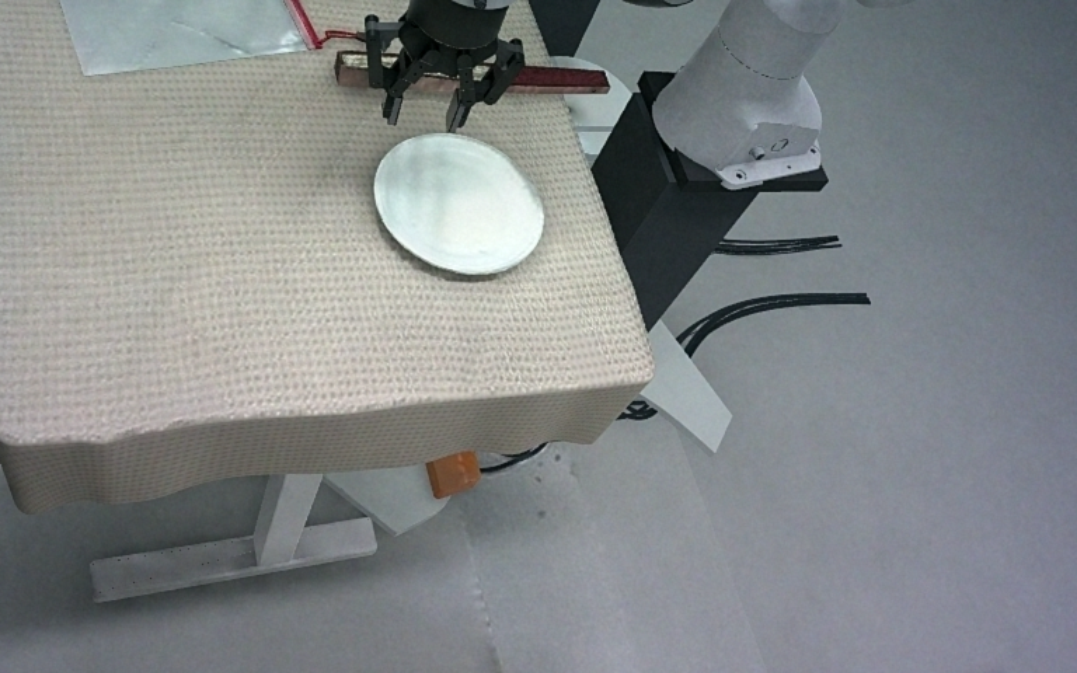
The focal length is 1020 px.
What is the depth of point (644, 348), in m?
1.042
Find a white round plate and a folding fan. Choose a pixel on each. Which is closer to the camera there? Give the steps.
White round plate: at (425, 182), depth ≈ 105.3 cm
Folding fan: at (592, 79), depth ≈ 121.5 cm
Depths: 105.3 < 121.5
Closer to the camera: white round plate
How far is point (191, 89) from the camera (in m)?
1.026
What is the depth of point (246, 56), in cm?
106.9
